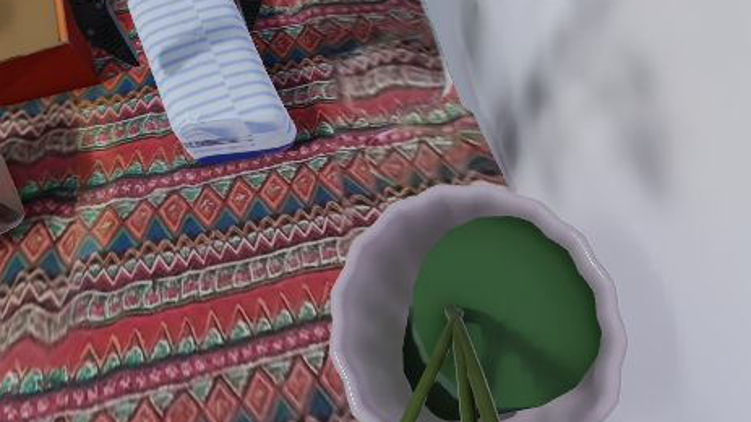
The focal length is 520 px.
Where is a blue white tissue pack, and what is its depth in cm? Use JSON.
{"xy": [179, 21], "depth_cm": 56.1}
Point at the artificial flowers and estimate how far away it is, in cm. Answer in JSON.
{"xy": [527, 323], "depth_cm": 25.7}
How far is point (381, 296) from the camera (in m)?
0.32
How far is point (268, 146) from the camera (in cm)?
56.1
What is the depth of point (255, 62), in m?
0.55
